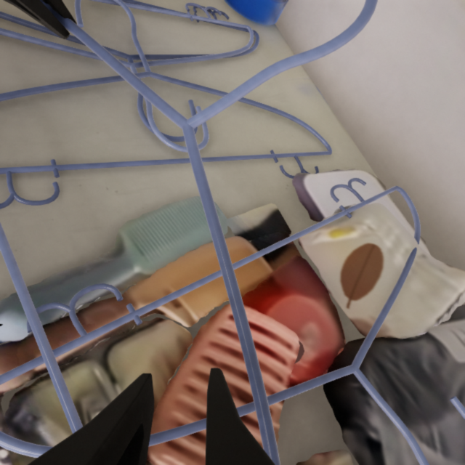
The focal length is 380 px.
Suppose you drive the end effector forward by 7 centimetres. Would you still come up short of the surface at (304, 333)? Write 1 for yes and 0 for no.
1
Suppose you drive the end effector forward by 10 centimetres. Would you still come up short of the surface at (244, 219)? Write 1 for yes and 0 for no.
1
Suppose you drive the end effector forward by 50 centimetres. Would you still come up short of the surface at (372, 198)? Write 1 for yes and 0 for no.
0
So is the surface at (244, 219) left of the fingers, or right of them?
Right.
Which side would I find the surface at (304, 333) on relative to my fingers, left or right?
Right.
which way to nudge the arm for the surface at (372, 198), left or right
Right.
